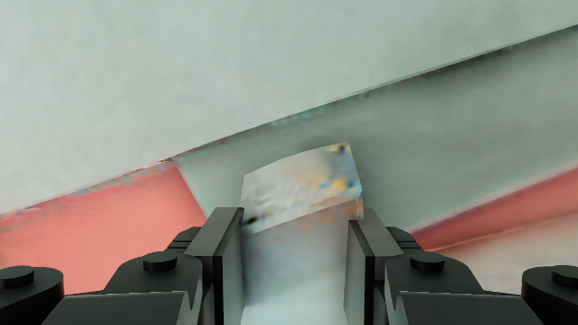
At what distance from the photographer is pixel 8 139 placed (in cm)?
12.9

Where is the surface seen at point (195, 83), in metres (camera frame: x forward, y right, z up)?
(0.122, -0.023, 0.019)

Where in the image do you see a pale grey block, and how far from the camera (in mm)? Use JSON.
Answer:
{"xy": [300, 291], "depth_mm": 110}

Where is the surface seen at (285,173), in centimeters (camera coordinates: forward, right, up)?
(11.7, -0.1, -0.3)

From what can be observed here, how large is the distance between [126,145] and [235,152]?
2.9cm

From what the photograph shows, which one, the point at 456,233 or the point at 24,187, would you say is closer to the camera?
the point at 24,187

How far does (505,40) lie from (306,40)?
0.154 ft

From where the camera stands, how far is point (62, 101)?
124 millimetres

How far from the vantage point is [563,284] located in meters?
0.065

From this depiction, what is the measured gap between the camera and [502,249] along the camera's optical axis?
149 mm

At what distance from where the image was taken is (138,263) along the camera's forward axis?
0.074m

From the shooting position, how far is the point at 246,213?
0.110 m

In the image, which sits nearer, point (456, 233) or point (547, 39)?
point (547, 39)

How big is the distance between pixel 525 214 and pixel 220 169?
95mm

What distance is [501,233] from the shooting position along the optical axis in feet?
0.515

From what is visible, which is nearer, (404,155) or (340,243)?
(340,243)

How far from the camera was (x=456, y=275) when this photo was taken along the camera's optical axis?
6.9cm
